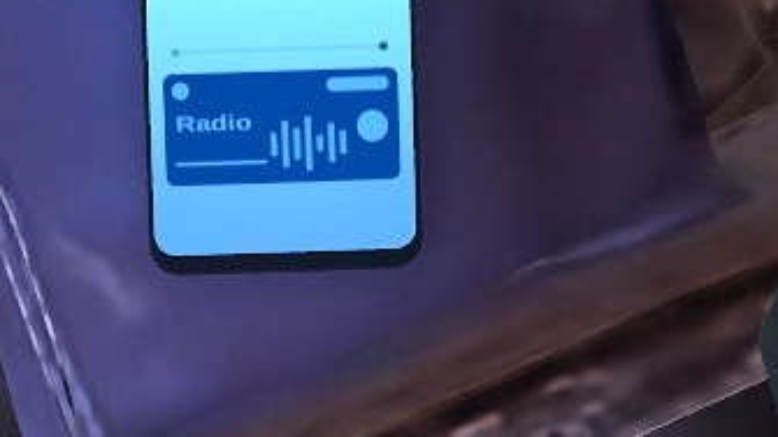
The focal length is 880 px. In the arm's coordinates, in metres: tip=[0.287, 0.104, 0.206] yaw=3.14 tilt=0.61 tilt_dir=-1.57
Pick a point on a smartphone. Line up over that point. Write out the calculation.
Smartphone: pixel (330, 77)
Where the gripper would land: (296, 196)
Offset right in the picture ≈ 0.009 m
Offset up in the picture ≈ 0.031 m
Picture right, in the arm's axes = (cos(yaw), sin(yaw)) = (cos(3.14), sin(3.14)) = (-1.000, 0.002)
Picture up, in the arm's axes = (-sin(yaw), cos(yaw)) = (-0.002, -1.000)
Move = offset right * picture right + offset up * picture up = 0.009 * (-1.000, 0.002) + 0.031 * (-0.002, -1.000) = (-0.009, -0.031) m
Goal = tip + move = (0.287, 0.104) + (-0.009, -0.031) = (0.278, 0.073) m
Length of the move = sqrt((-0.009)^2 + (-0.031)^2) = 0.032 m
Lined up to begin with (within 0.02 m)? 0.032 >= 0.02, so no
